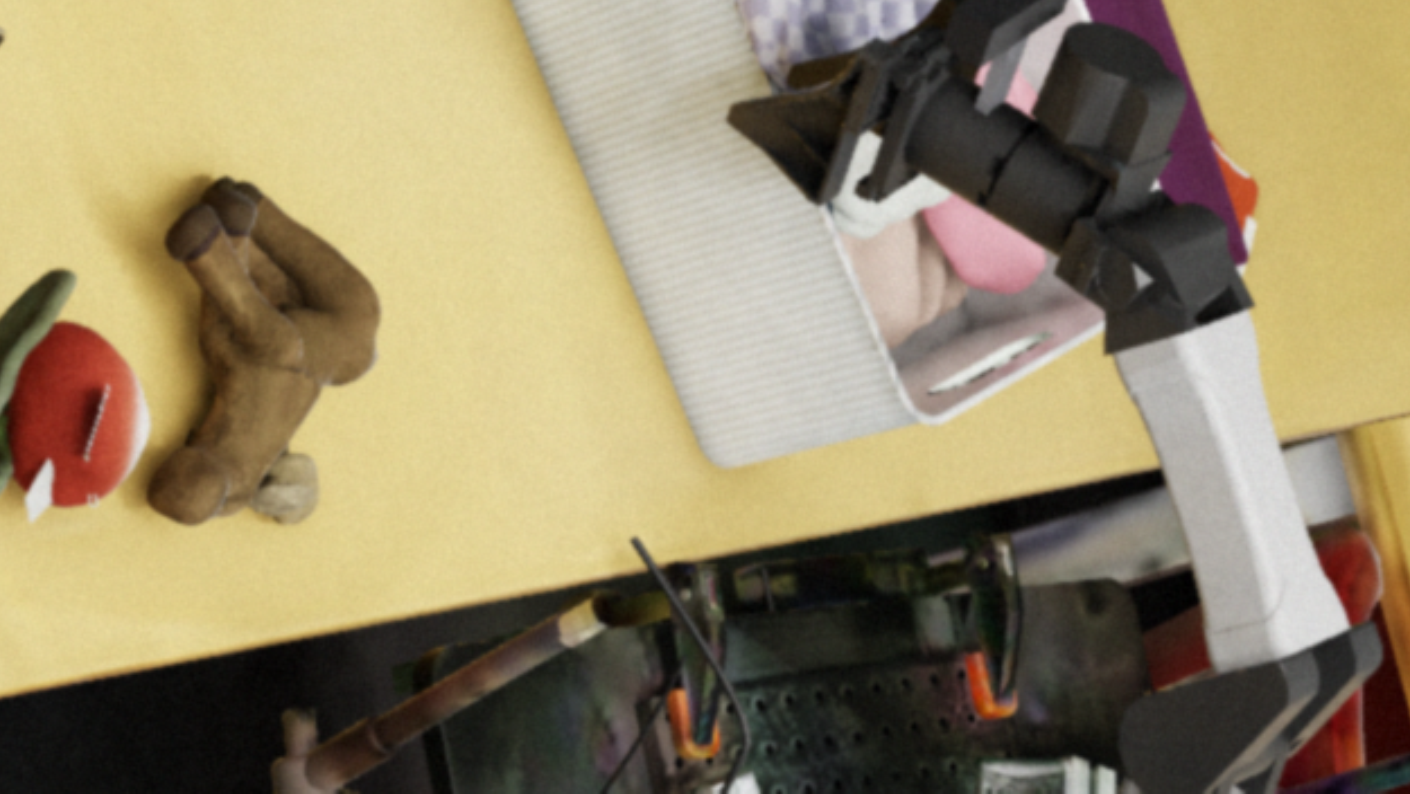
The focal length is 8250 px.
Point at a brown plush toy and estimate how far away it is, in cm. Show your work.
Location: (287, 292)
Edges: (256, 511), (278, 207)
Apparent size = sqrt((278 - 256)**2 + (511 - 207)**2) = 305 px
True size ~ 16.9 cm
Depth = focal length * true size / apparent size = 8250 * 16.9 / 305 = 457.1 cm
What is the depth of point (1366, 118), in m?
5.217
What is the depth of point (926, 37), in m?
4.416
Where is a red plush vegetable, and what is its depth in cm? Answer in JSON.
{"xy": [48, 425], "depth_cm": 421.0}
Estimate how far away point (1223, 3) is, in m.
5.139
